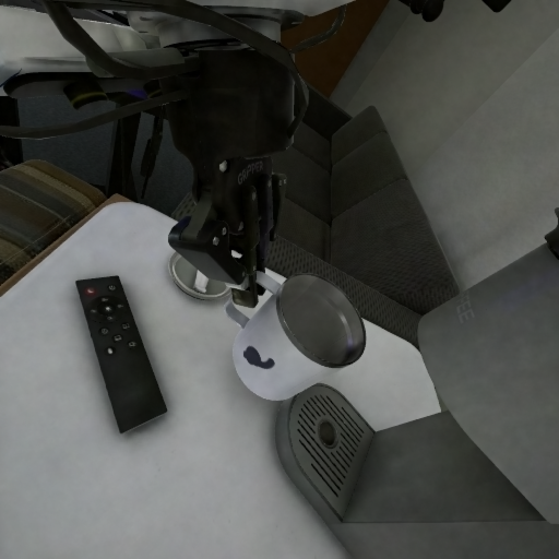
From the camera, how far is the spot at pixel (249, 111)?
About 13.8 centimeters.
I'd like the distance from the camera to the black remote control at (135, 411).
About 23.3 centimeters.
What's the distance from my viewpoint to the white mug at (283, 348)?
About 21.2 centimeters.
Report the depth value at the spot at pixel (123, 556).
About 19.2 centimeters.
